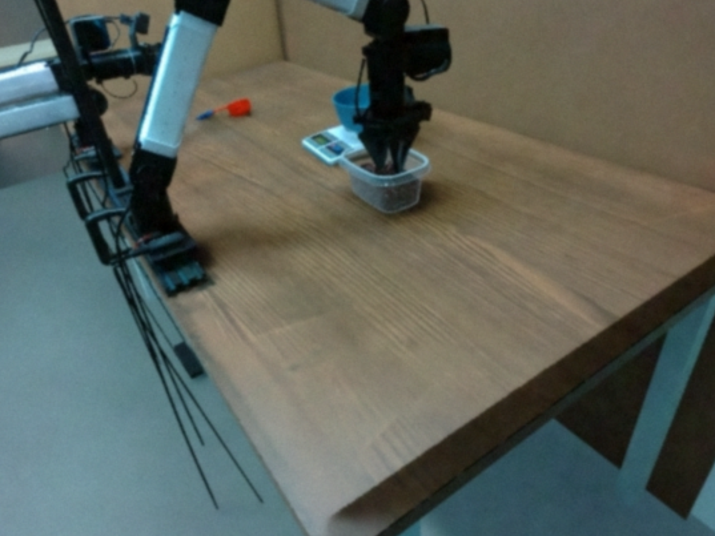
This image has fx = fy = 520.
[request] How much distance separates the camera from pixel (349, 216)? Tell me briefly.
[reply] Depth: 883 mm.
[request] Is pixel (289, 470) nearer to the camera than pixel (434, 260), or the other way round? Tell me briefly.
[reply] It looks like pixel (289, 470) is nearer.
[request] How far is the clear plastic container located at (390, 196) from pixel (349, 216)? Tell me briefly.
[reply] ~81 mm
